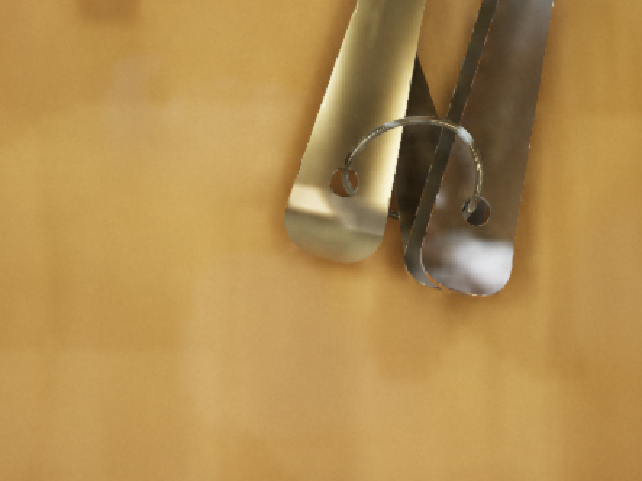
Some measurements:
<question>Give me the depth of the measuring spoons located at (354, 122).</question>
<answer>0.203 m.</answer>
<question>Please compute the straight-line distance between the measuring spoons located at (354, 122) and point (442, 122).</question>
<answer>0.019 m.</answer>
<question>Could you work out the distance between point (94, 158) and point (506, 61)?</question>
<answer>0.094 m.</answer>
<question>camera to point (565, 225) distance pls</question>
<answer>0.215 m.</answer>
<question>what depth is point (94, 158) at</question>
<answer>0.214 m.</answer>
<question>How far back from the lens is point (506, 61)?</question>
<answer>0.207 m.</answer>
<question>Guess how far point (442, 122) is from the lens.</question>
<answer>0.199 m.</answer>
